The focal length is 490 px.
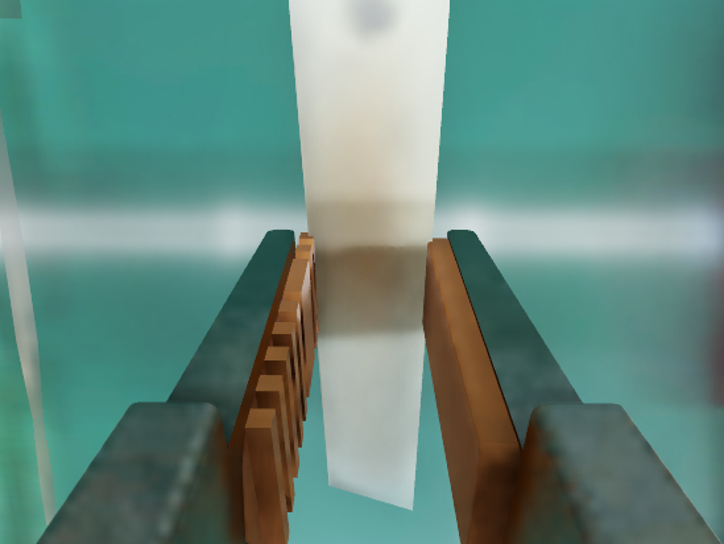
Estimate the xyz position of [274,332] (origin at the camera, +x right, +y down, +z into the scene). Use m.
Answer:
(-0.009, 0.006, 0.049)

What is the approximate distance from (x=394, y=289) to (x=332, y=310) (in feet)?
0.033

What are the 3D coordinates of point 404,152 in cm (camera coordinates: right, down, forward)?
(0.5, -1.5, 6.2)

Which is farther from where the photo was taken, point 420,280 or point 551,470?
point 420,280

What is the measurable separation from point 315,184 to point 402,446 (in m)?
0.051

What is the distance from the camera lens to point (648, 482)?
28 millimetres

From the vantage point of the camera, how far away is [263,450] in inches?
1.54

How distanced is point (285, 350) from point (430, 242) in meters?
0.030

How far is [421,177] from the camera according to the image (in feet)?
0.210

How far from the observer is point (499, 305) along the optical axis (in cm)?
5.3

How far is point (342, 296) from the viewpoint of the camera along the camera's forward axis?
0.239 ft

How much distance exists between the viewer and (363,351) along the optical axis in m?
0.078

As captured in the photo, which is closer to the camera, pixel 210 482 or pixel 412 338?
pixel 210 482

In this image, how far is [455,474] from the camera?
47mm

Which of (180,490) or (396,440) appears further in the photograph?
(396,440)

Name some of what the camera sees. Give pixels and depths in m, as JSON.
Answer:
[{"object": "flat strip", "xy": [348, 104], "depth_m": 0.060}]

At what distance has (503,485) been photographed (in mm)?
38
